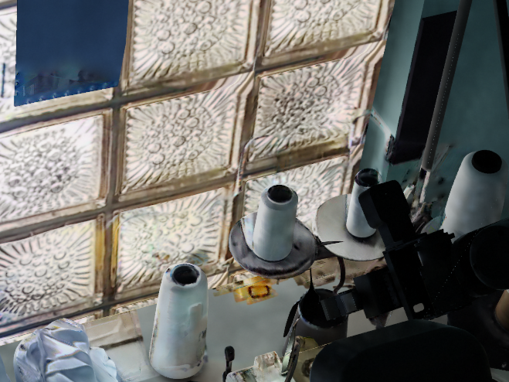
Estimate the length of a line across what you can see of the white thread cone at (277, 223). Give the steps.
Physical size ~ 5.2 cm
Endpoints: (255, 221), (294, 226)
Size in pixels = sqrt((294 - 255)**2 + (226 - 221)**2) = 39 px
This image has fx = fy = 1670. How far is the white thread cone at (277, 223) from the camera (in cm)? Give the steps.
Depth = focal length * physical size / size in pixels = 1670 * 5.2 / 39 = 222.7 cm
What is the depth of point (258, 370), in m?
2.05
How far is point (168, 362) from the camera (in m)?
2.23
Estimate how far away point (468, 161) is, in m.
2.13
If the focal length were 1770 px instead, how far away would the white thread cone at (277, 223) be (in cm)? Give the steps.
Depth = focal length * physical size / size in pixels = 1770 * 5.2 / 39 = 236.0 cm
